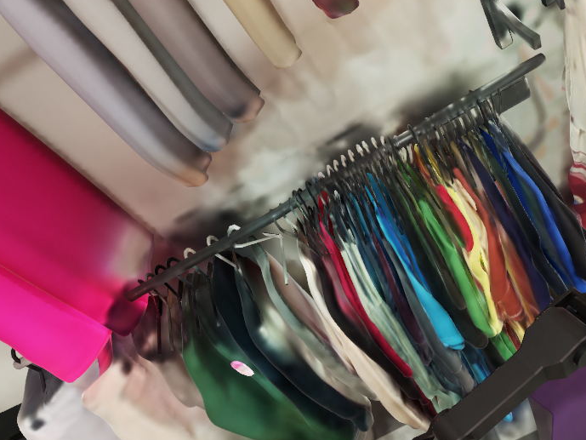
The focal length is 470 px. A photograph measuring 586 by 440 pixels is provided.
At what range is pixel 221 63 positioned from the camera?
925 mm

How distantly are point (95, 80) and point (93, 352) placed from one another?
0.501 meters

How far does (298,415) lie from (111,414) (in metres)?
0.446

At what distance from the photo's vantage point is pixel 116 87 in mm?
946

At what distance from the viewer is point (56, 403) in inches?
43.48

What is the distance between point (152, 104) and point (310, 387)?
2.220ft

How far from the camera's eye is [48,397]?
1.115 metres

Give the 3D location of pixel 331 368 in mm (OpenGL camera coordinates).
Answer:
(87, -314, -984)

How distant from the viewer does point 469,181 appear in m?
0.958

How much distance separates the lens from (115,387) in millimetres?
984

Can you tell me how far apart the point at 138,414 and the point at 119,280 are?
0.269 metres

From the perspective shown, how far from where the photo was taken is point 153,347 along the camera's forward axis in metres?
1.053

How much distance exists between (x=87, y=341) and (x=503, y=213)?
813 millimetres

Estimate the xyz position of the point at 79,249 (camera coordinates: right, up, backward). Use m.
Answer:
(-0.392, -0.062, -1.011)

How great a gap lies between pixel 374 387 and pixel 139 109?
735mm

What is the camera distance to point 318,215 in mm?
1024

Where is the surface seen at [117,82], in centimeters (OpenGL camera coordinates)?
(-30.2, 24.6, -95.8)

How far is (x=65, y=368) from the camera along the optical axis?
96.2 cm
